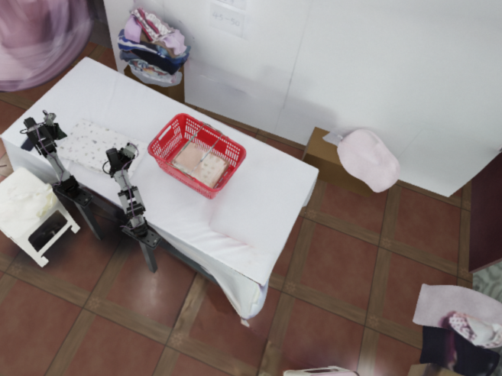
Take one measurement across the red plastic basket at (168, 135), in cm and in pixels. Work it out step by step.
Actual size ≈ 37.1 cm
Edges: (177, 180), (213, 127)
Size in the image = √((213 - 177)² + (180 - 127)²) = 64 px
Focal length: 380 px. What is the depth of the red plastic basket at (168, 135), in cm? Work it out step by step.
Distance from the camera = focal length · actual size / size in the image = 380 · 37.1 / 64 = 220.3 cm
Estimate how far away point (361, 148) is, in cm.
285.4
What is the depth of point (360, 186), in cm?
305.9
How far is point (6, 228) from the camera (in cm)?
226.0
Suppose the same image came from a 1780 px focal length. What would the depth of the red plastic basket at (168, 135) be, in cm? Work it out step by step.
Distance from the camera = focal length · actual size / size in the image = 1780 · 37.1 / 64 = 1031.8 cm
